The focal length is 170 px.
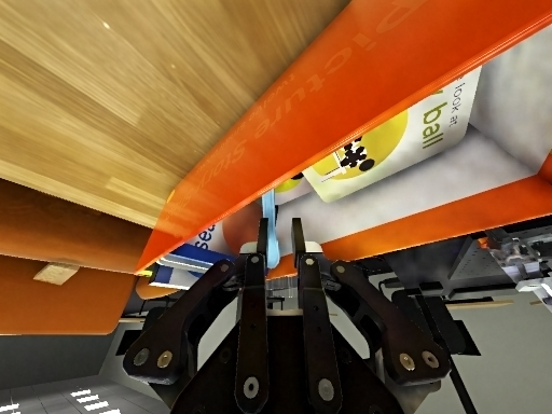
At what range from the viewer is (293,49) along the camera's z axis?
3.97 inches

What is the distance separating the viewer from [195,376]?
66 mm

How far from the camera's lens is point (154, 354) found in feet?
0.227

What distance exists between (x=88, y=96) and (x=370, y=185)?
0.735ft

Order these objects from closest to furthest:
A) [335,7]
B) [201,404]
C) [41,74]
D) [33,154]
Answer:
1. [201,404]
2. [335,7]
3. [41,74]
4. [33,154]

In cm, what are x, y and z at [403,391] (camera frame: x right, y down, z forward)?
(5.0, 7.3, 6.6)

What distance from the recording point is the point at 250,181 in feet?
0.232

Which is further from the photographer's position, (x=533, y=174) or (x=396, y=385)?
(x=533, y=174)

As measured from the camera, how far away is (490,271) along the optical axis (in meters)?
0.514

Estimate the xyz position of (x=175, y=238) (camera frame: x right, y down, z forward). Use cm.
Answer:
(-6.4, 2.0, 10.7)

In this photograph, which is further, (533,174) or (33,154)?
(33,154)

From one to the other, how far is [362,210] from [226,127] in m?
0.133

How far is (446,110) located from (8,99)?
0.952 feet

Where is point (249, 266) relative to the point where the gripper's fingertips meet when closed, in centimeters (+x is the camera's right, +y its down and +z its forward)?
(-2.0, 1.8, -4.8)

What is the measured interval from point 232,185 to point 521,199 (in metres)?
0.149

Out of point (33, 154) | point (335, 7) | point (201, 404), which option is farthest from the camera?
point (33, 154)

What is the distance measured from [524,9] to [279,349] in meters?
0.114

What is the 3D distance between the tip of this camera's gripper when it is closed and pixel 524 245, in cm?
46.7

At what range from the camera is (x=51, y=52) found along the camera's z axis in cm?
10.0

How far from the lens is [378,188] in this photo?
140 millimetres

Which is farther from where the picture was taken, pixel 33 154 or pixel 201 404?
pixel 33 154

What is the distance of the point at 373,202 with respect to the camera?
0.139 m

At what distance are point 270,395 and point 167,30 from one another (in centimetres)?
17.9

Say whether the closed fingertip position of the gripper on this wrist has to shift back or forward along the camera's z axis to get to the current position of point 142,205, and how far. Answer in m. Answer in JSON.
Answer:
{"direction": "forward", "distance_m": 0.072}

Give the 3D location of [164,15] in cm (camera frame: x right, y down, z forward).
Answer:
(-5.9, -10.1, 8.9)

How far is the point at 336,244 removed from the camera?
0.144 m

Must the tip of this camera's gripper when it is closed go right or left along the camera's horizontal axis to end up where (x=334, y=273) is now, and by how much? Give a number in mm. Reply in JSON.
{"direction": "right", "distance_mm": 31}
